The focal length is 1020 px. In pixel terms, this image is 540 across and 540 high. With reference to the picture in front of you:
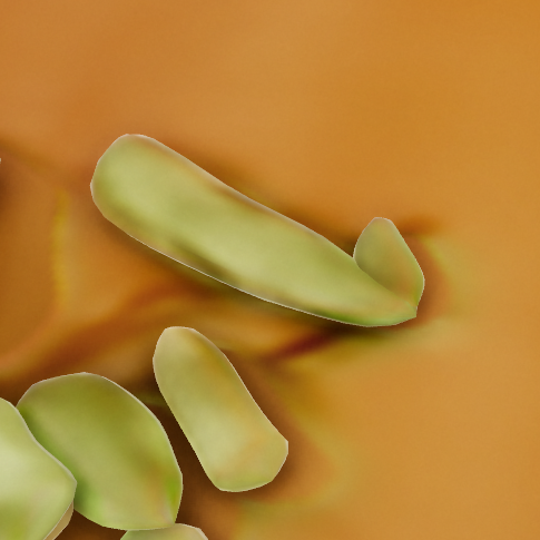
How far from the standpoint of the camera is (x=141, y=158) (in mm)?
141

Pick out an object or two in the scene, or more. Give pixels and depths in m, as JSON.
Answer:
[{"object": "long pod", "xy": [156, 215], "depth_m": 0.134}, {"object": "small green pod", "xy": [212, 392], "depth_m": 0.112}]

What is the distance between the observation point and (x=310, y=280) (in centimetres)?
12.6

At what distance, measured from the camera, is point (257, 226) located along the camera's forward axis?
0.432ft

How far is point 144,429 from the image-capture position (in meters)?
0.108

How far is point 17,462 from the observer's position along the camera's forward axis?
0.101m

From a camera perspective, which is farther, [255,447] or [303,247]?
[303,247]

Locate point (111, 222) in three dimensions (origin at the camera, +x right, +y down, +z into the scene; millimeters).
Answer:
(-21, -6, 137)

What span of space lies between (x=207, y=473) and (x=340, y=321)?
0.093ft

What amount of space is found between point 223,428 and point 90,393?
15mm

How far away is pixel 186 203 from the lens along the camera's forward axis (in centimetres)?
13.5

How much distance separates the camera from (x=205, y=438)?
109 mm

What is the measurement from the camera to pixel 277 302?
0.127 metres

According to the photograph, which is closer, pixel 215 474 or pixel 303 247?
pixel 215 474

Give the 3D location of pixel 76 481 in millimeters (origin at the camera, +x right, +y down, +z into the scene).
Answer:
(-19, 21, 102)
